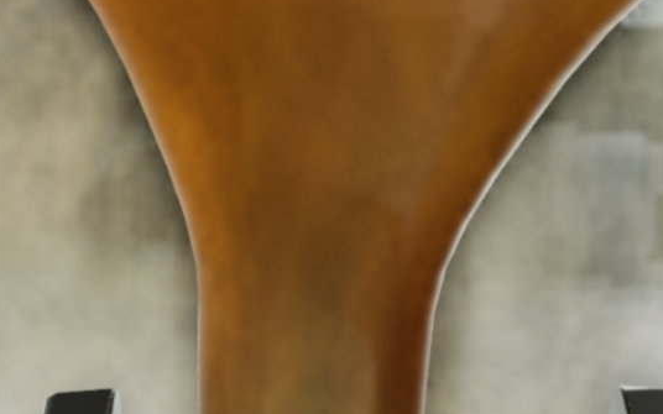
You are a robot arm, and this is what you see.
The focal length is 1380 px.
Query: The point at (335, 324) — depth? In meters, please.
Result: 0.129
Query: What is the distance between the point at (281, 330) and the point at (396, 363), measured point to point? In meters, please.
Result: 0.012
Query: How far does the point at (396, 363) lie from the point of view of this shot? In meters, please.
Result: 0.133
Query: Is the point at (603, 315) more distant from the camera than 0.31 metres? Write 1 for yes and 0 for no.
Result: 0
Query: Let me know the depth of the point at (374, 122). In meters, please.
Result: 0.119
